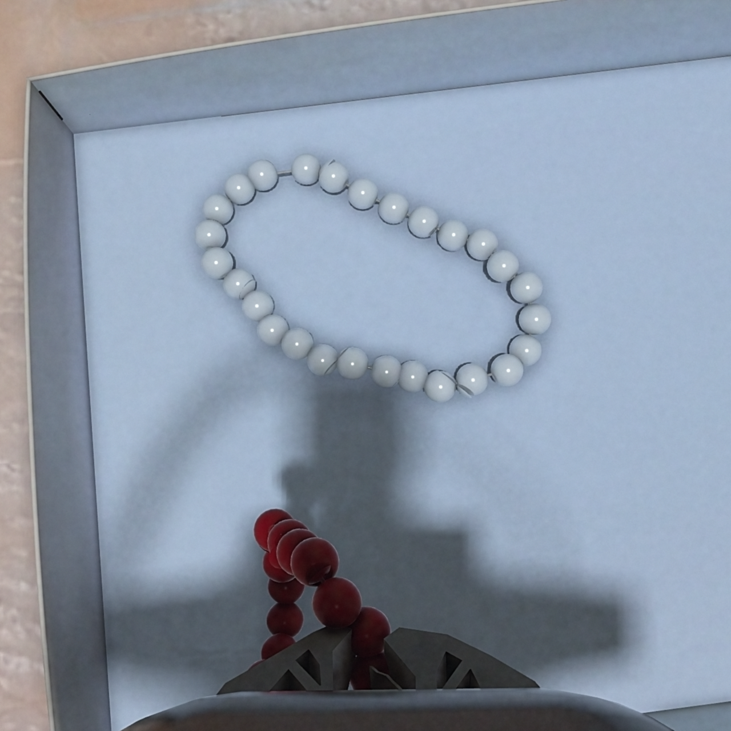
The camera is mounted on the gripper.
(1) What's the range from the camera to the red bead bracelet seen at (313, 558) in cm? Answer in JSON.
Solution: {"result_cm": 16.7}
(2) What's the range from the camera to the white bead bracelet seen at (484, 239) in cm? Answer in JSON.
Solution: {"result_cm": 26.7}
(3) Depth of the spot at (694, 79) from the viewer in cm? Answer in JSON.
Solution: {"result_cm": 28.9}
(4) camera to the spot at (255, 386) distance pls
Use cm. Answer in JSON.
Solution: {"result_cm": 27.0}
(5) Tell me the distance from the viewpoint to the spot at (316, 230). Use cm. Answer in JSON.
Solution: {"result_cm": 28.0}
(6) From where this photo was taken, how far away is the spot at (50, 29) in cm? Answer in JSON.
Solution: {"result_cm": 28.8}
